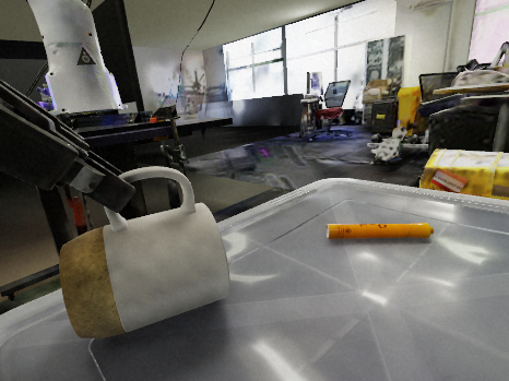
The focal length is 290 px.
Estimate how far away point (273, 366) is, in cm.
19.9
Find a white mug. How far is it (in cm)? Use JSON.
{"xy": [141, 293], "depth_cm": 20.1}
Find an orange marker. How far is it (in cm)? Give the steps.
Position in the image: (342, 228)
Opposite edges: (326, 231), (407, 231)
Size in the image = 407 − 326 = 81 px
Actual size ≈ 9.2 cm
Distance = focal length × actual size ÷ size in the image = 290 × 9.2 ÷ 81 = 32.9 cm
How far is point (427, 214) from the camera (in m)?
0.398
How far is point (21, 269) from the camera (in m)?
1.624
